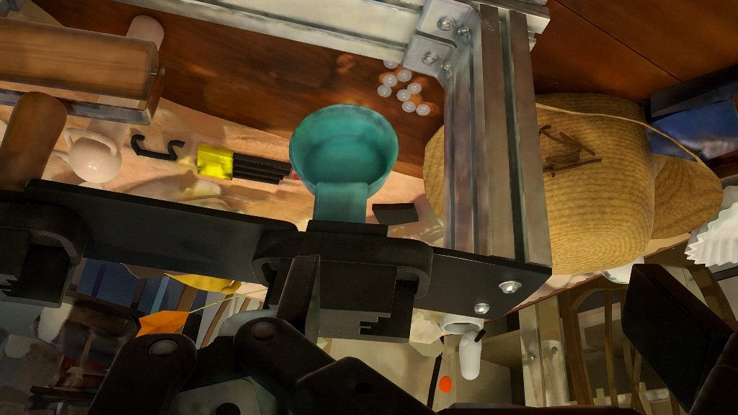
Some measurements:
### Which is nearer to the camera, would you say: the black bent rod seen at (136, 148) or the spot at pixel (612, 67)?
spot at pixel (612, 67)

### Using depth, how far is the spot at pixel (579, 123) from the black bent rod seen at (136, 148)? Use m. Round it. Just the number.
0.51

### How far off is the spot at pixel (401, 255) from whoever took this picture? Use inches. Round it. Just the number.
12

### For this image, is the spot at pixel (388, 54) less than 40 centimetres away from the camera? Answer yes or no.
no

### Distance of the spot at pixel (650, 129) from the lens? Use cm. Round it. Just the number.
56

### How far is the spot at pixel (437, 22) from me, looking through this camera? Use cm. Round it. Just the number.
45

